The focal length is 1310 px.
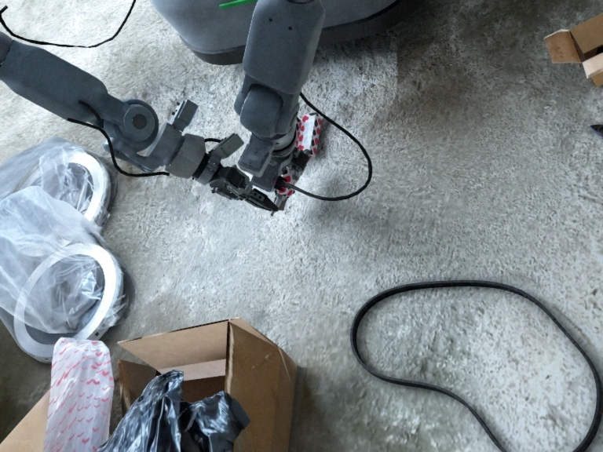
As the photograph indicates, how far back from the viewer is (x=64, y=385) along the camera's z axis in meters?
2.292

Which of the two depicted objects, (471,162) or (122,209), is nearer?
(471,162)

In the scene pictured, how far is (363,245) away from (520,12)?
1.687 ft

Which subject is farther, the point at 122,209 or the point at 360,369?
the point at 122,209

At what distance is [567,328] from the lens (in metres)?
2.016

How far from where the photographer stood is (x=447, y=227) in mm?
2222

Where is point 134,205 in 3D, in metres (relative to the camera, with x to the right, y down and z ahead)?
(-0.335, -0.040, 2.635)

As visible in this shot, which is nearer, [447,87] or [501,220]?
[501,220]

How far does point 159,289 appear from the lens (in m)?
2.486

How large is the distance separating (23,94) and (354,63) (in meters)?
0.646

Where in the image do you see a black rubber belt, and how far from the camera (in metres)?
(594, 424), 1.899 metres

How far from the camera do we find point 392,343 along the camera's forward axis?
2.163 m

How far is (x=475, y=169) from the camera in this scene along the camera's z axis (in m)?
2.252

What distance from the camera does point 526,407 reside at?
1.985 metres

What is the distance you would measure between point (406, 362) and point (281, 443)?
244 millimetres

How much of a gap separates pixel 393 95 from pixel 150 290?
59.0cm

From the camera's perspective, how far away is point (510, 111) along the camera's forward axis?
7.466ft

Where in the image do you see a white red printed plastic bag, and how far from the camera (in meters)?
(71, 421), 2.241 meters

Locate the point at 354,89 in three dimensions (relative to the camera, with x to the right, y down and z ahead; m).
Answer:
(0.100, -0.260, 2.489)
